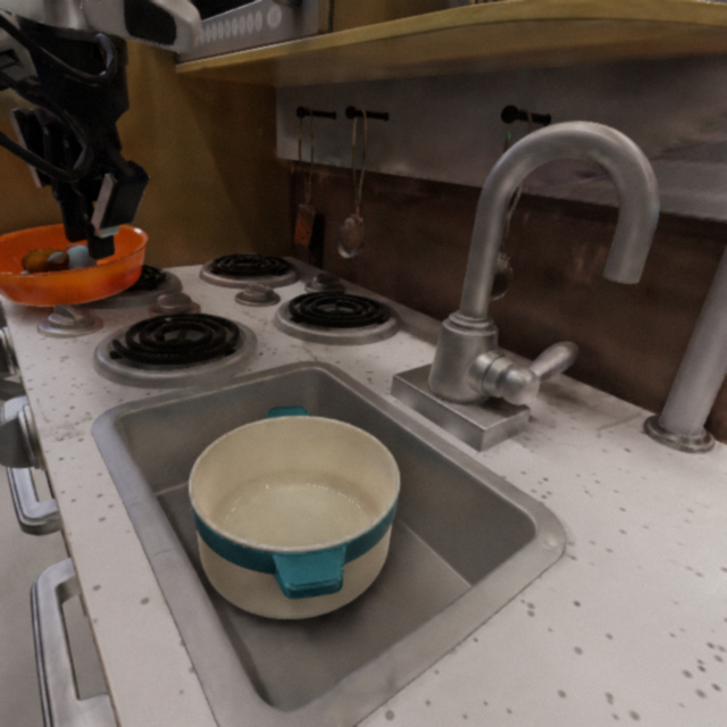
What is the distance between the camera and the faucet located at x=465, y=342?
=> 12.2 inches
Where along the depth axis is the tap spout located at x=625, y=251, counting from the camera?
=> 9.7 inches
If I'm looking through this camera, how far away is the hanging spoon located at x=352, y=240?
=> 21.0 inches
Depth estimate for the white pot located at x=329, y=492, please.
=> 13.9 inches
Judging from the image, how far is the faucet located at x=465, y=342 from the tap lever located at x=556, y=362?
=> 2.5 inches
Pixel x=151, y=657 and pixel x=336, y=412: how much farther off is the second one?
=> 8.3 inches
